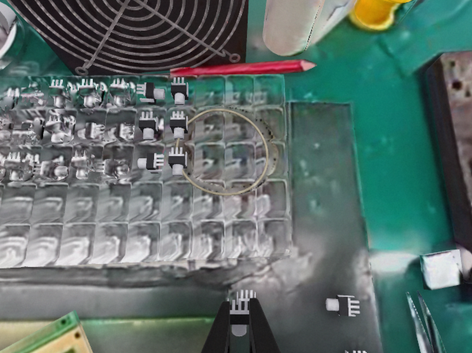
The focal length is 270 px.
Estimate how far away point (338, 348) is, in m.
0.151
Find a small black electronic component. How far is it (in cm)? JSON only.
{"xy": [239, 318], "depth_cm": 11.3}
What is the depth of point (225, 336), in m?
0.090
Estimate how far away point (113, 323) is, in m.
0.153
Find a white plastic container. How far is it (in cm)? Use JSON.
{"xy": [301, 5], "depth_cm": 15.5}
